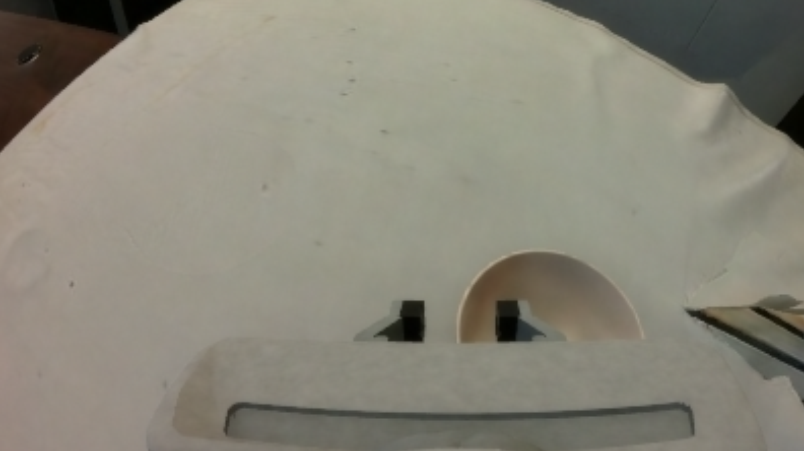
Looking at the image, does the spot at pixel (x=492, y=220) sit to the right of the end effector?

Yes.

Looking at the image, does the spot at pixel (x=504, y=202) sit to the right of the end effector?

Yes.

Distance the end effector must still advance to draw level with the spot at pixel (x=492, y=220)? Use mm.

Around 151 millimetres to go.

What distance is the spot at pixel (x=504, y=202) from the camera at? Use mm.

It's 361 millimetres away.

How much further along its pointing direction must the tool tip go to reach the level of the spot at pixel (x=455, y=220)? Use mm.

Around 144 millimetres to go.

